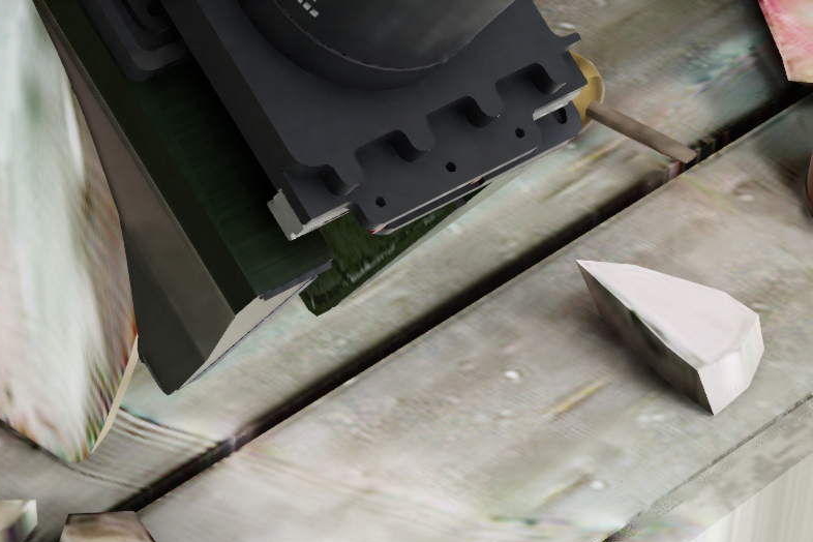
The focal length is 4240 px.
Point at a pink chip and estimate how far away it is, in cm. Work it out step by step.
Pixel: (686, 324)
Endpoints: (597, 261), (751, 377)
Size in pixels = sqrt((751 - 597)^2 + (377 - 261)^2) = 193 px
Real size ≈ 5.2 cm
Depth = focal length * real size / size in pixels = 4240 * 5.2 / 193 = 114.2 cm
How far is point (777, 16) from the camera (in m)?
1.24
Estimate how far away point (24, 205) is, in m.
1.04
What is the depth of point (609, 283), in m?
1.11
